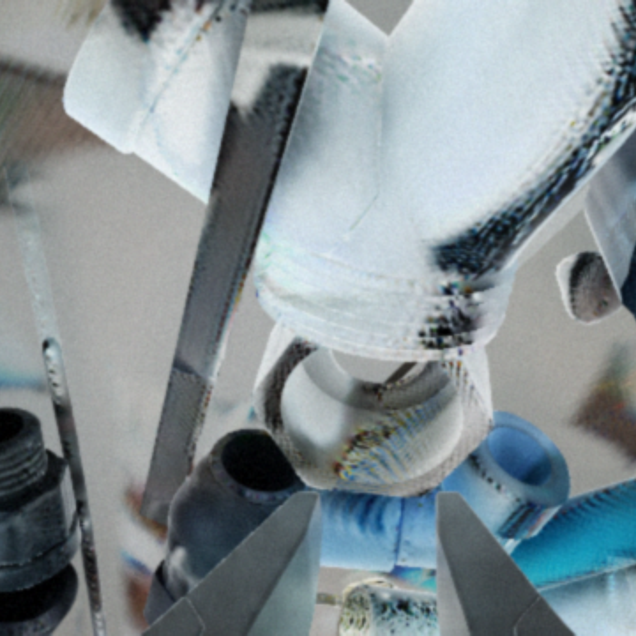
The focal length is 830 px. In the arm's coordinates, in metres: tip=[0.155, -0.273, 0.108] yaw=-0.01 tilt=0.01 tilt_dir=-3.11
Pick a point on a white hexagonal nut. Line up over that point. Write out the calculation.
White hexagonal nut: at (380, 446)
Going straight down, the gripper lands at: (391, 329)
Offset right in the image ≈ -0.003 m
Offset up in the image ≈ -0.022 m
Image right, in the arm's axes = (cos(yaw), sin(yaw)) = (cos(-0.01), sin(-0.01)) = (1.000, -0.010)
Image up, in the arm's axes = (-sin(yaw), cos(yaw)) = (0.010, 1.000)
Move = offset right * image right + offset up * image up = -0.003 * (1.000, -0.010) + (-0.022) * (0.010, 1.000) = (-0.003, -0.022) m
Goal = tip + move = (0.155, -0.273) + (-0.003, -0.022) = (0.152, -0.295) m
Length of the move = sqrt((-0.003)^2 + (-0.022)^2) = 0.022 m
Lined up to begin with (within 0.02 m)? 0.022 >= 0.02, so no
